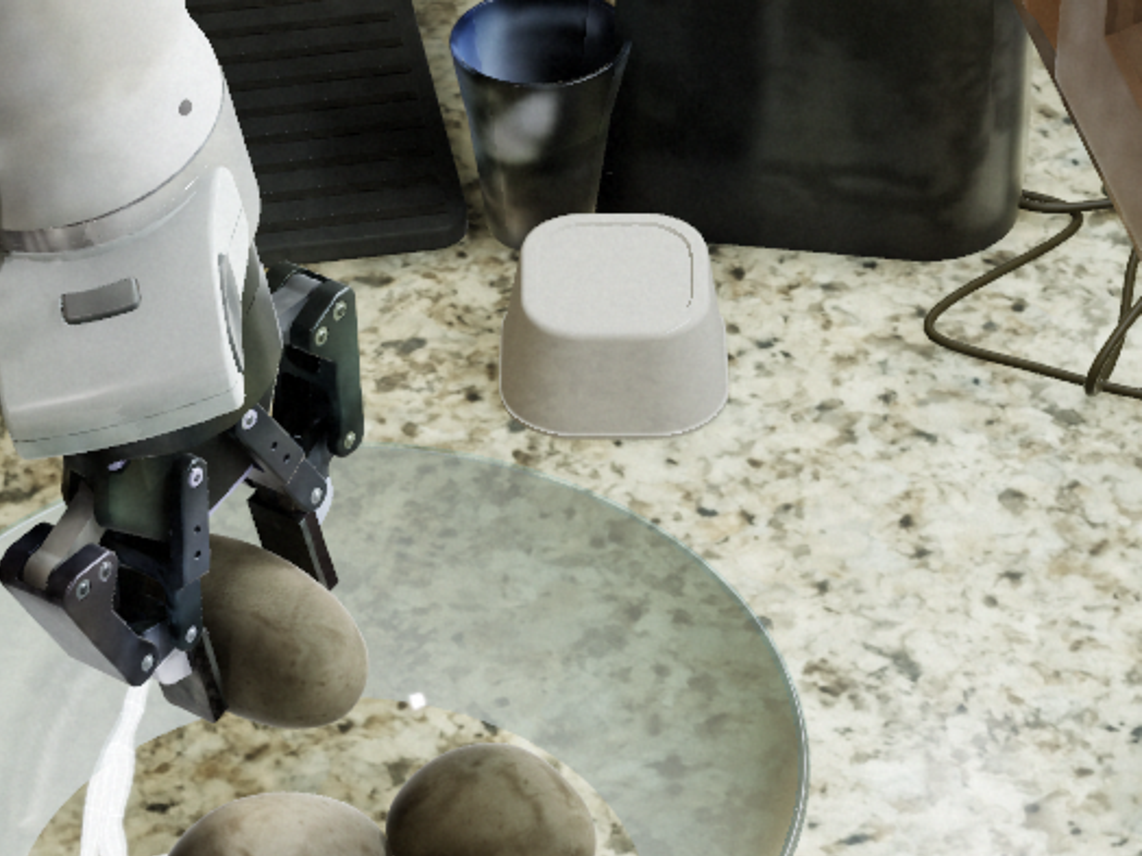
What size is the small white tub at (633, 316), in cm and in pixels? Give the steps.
Physical size ≈ 8.2 cm
Edges: (501, 326), (725, 326)
Size in the image = 725 - 501 = 224 px
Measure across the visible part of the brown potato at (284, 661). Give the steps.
Physical size ≈ 5.2 cm
Edges: (284, 560), (284, 729)
Size in the image = 729 - 560 = 169 px
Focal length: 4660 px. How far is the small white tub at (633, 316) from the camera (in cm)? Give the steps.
Distance = focal length * physical size / size in the image = 4660 * 8.2 / 224 = 170.6 cm
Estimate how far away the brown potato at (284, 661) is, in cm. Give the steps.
Distance = focal length * physical size / size in the image = 4660 * 5.2 / 169 = 143.4 cm
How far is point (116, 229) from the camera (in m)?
1.25
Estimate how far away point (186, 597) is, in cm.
137.6
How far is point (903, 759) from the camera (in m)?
1.55
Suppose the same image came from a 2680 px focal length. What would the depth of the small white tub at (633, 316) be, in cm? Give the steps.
Distance = focal length * physical size / size in the image = 2680 * 8.2 / 224 = 98.1 cm
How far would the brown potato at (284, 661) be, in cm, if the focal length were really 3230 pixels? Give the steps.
Distance = focal length * physical size / size in the image = 3230 * 5.2 / 169 = 99.4 cm
